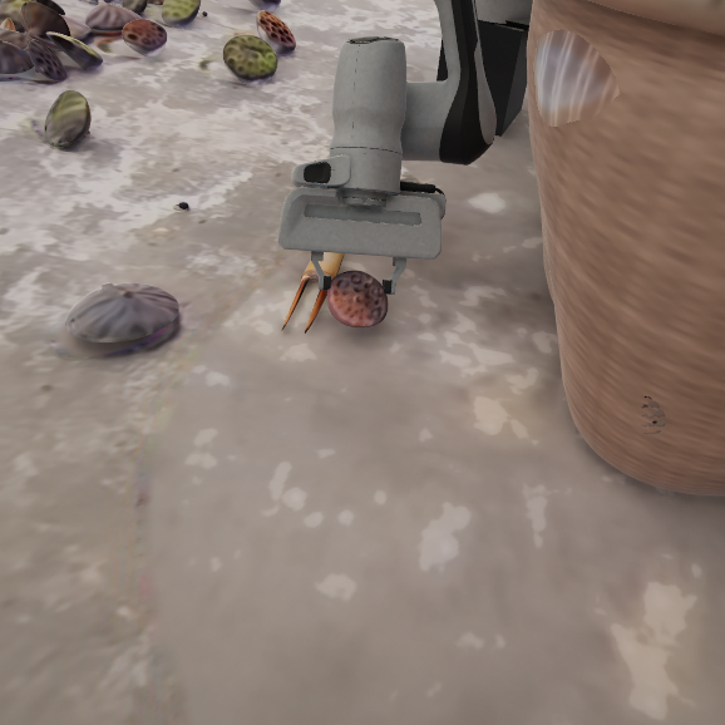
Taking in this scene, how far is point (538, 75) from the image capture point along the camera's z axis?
2.048ft

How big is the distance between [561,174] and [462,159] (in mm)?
291

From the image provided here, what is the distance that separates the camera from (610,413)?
66.3 cm

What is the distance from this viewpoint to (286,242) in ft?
2.758

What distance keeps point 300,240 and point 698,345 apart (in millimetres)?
470

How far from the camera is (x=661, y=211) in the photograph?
50.5 cm

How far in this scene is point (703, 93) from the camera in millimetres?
459

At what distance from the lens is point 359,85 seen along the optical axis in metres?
0.800

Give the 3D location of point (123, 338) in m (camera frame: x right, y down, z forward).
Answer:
(-0.277, -0.028, 0.816)

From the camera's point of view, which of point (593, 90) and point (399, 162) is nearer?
point (593, 90)

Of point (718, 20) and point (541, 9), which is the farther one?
point (541, 9)

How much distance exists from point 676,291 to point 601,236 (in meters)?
0.077

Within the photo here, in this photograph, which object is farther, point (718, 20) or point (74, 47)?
point (74, 47)

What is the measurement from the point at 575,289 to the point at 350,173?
0.316 metres

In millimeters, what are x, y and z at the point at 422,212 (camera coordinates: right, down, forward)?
(72, -182, 855)

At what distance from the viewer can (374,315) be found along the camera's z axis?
86.1 cm

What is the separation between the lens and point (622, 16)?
50.5cm
